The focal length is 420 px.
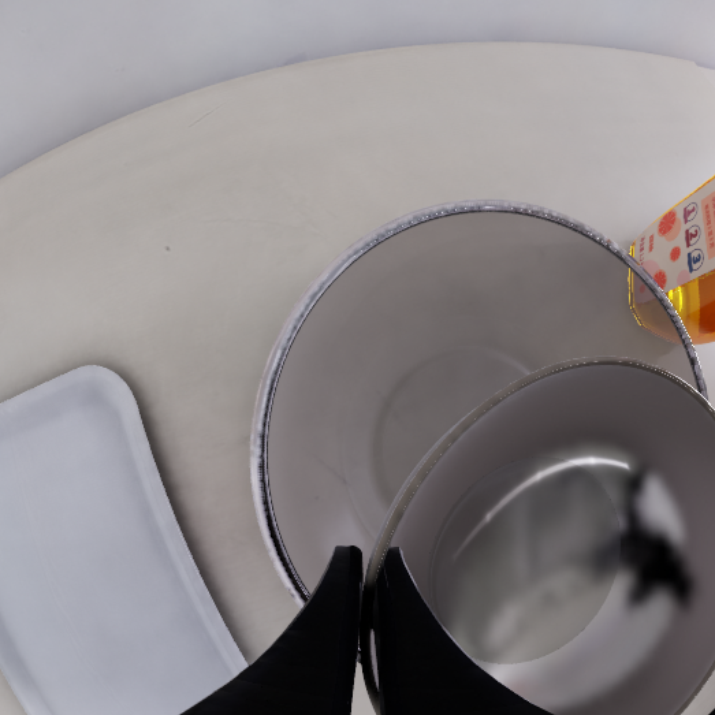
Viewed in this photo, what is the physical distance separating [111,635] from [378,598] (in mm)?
222

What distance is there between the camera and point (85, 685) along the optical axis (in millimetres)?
172

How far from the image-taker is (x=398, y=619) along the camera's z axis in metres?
0.068

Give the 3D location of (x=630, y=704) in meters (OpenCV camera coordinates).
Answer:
(0.094, 0.125, 0.088)

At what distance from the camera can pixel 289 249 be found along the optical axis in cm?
24.0

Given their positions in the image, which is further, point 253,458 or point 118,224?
point 118,224

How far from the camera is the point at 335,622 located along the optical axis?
0.223ft

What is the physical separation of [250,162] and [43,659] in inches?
14.56

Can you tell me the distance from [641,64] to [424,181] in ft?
1.240

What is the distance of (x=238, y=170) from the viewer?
0.814 ft

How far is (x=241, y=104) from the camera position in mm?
260

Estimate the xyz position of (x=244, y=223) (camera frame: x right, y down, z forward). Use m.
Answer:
(-0.070, -0.082, 0.241)

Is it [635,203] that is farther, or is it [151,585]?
[635,203]

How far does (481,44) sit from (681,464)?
0.374 m

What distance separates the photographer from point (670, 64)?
13.34 inches

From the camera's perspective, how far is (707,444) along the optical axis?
0.105 metres

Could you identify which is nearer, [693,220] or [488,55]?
[693,220]
